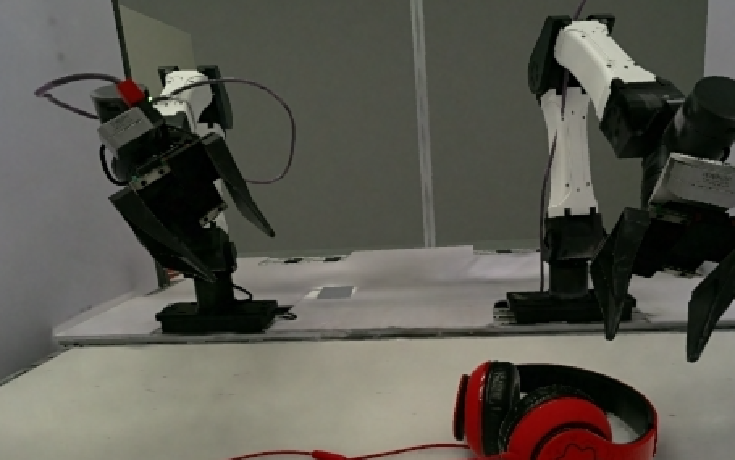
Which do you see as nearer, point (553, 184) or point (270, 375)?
point (270, 375)

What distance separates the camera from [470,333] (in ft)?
2.436

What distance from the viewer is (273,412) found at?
0.548 metres

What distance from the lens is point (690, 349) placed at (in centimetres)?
39.6

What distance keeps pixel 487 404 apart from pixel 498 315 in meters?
0.416

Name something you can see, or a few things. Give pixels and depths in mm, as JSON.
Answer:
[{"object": "red headphone cable", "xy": [330, 459], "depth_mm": 441}]

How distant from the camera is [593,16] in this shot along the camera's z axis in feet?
2.105

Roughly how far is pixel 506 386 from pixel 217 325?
0.583 metres

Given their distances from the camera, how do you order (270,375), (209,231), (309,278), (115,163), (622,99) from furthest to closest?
(309,278)
(209,231)
(270,375)
(115,163)
(622,99)

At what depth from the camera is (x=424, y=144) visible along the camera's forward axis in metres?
1.295

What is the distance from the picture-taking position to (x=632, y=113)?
475 millimetres

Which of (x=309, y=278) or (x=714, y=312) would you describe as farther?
(x=309, y=278)

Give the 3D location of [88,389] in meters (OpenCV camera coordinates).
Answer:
(-0.367, 0.214, 0.659)

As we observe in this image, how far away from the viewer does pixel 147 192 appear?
0.529 m

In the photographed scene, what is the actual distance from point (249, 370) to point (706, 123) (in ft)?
1.986

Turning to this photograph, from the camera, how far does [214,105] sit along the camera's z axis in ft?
2.853

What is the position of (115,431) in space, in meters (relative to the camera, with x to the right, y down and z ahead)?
(-0.276, 0.225, 0.546)

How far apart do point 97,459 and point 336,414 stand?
0.240 meters
